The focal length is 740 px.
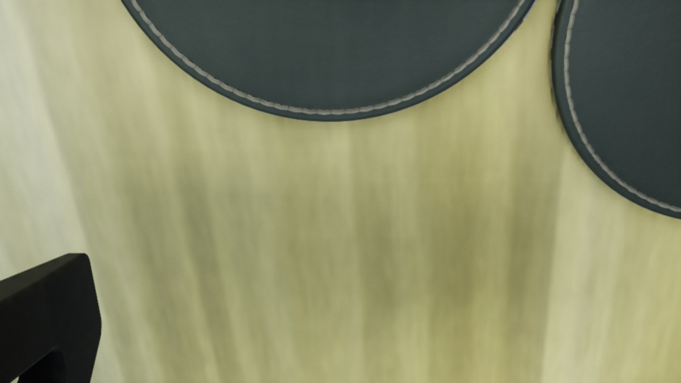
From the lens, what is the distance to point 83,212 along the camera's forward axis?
0.205 meters

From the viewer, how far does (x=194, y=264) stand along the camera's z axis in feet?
0.697

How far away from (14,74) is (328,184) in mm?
84

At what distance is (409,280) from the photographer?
0.701 feet

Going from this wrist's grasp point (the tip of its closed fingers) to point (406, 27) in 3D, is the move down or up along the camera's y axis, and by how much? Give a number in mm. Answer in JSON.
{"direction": "up", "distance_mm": 53}

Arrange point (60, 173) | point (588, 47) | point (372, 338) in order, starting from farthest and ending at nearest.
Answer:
1. point (372, 338)
2. point (60, 173)
3. point (588, 47)

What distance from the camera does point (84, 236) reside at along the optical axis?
0.208m

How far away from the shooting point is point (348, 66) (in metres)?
0.178

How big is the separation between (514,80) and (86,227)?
12.2 centimetres

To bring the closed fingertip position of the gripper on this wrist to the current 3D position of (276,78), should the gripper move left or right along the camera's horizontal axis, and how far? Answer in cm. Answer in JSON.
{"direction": "left", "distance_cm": 2.4}

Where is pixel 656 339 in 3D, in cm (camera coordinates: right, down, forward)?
(9.5, 4.4, 22.2)

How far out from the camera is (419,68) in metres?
0.178

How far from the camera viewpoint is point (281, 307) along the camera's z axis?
21.9cm

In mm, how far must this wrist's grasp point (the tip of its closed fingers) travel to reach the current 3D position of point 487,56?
85

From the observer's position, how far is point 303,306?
0.219 meters

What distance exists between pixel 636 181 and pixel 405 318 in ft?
0.248

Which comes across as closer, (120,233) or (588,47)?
(588,47)

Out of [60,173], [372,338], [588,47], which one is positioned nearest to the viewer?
[588,47]

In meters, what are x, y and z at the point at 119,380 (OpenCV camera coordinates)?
(-0.070, 0.060, 0.235)

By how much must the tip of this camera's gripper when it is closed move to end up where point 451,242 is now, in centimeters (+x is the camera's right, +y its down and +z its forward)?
(2.3, 0.0, 9.7)

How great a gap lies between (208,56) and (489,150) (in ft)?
0.247

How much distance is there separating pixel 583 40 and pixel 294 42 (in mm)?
68

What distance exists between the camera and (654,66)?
17.6 centimetres

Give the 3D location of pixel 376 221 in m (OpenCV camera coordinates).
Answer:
(0.010, 0.008, 0.204)

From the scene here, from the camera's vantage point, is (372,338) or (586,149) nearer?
(586,149)

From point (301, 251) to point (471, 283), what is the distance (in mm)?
50

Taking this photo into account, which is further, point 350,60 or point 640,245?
point 640,245
